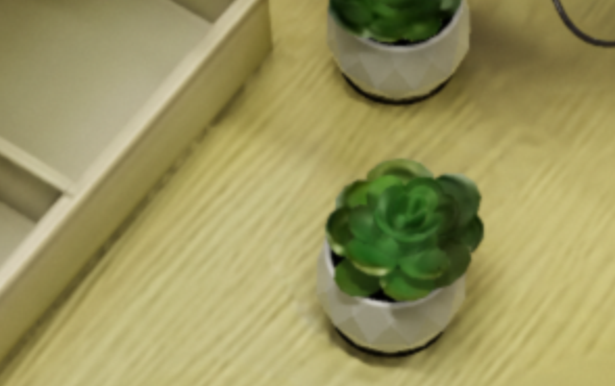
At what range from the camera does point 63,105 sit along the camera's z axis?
1533 mm

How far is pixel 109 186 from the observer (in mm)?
1475

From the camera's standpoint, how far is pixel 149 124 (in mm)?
1477

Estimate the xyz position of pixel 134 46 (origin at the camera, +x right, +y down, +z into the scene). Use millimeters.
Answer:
(-78, -66, 1549)

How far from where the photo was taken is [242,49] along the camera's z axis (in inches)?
59.96

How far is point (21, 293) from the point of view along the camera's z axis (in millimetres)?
1452

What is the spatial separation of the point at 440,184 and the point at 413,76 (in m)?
0.084

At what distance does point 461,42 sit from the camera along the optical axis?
1521 mm

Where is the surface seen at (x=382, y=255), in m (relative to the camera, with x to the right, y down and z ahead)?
(0.031, 0.026, 1.428)

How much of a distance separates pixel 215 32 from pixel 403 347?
0.162 metres

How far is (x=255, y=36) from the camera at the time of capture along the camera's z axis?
1.528 m

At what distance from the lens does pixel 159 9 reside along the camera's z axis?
5.118ft

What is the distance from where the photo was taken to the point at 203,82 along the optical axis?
59.23 inches

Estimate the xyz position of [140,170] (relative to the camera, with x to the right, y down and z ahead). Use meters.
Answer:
(-0.072, -0.010, 1.494)
